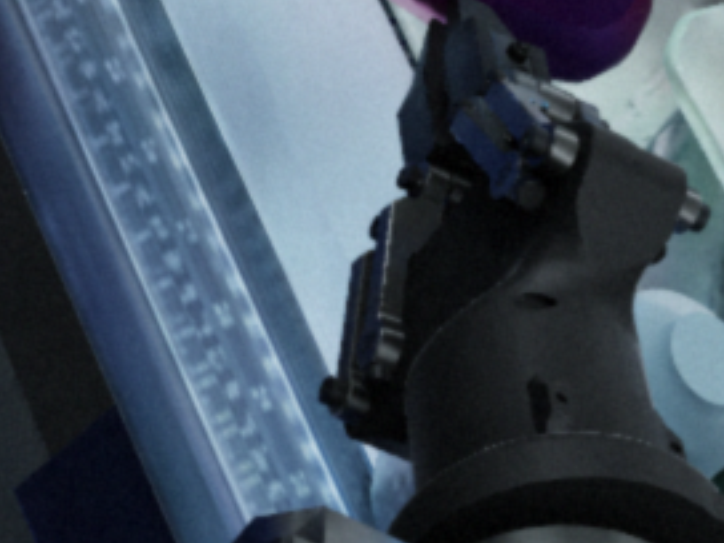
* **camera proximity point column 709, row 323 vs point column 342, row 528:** point column 342, row 528
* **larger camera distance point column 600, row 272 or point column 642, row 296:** point column 642, row 296
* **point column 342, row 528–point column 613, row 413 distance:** 8.2 cm
